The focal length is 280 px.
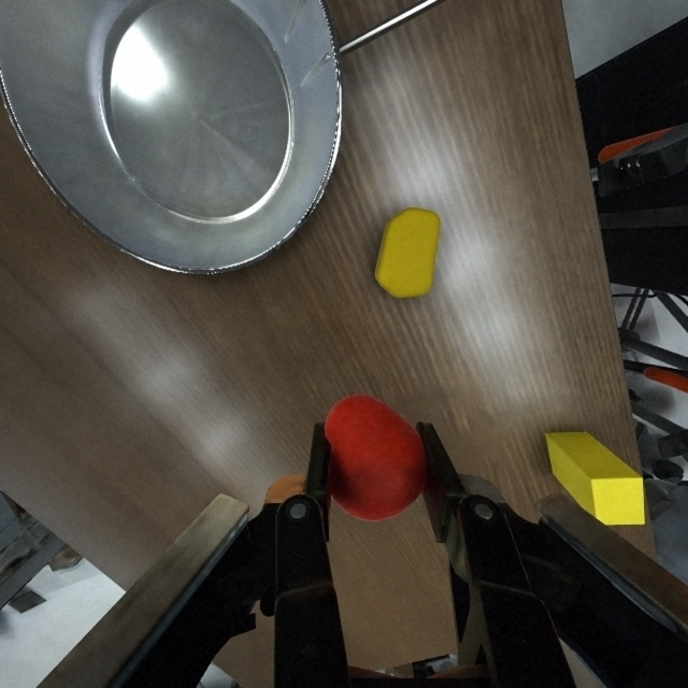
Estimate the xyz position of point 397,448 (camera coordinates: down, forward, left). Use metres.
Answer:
(0.036, 0.096, -0.018)

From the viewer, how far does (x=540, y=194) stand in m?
0.14

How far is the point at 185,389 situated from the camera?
0.19 m

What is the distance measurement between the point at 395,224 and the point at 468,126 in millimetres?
58

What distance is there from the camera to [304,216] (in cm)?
12.7

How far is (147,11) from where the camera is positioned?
121 mm

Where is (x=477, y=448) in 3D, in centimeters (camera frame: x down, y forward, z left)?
(7.5, 20.2, -9.6)

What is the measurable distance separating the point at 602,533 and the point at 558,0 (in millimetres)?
198

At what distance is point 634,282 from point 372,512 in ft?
1.53

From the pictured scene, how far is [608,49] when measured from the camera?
659 millimetres

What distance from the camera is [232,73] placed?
0.419 ft

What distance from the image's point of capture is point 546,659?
46 mm

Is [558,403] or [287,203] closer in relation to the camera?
[287,203]

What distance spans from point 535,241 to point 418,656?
0.42 metres

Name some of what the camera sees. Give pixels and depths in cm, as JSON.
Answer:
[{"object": "yellow block", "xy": [607, 473], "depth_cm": 16.1}, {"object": "red rounded toy", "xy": [382, 467], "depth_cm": 9.4}]

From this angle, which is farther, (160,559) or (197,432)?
(197,432)

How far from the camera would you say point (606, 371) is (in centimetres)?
17.9

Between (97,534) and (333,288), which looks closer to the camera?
(333,288)
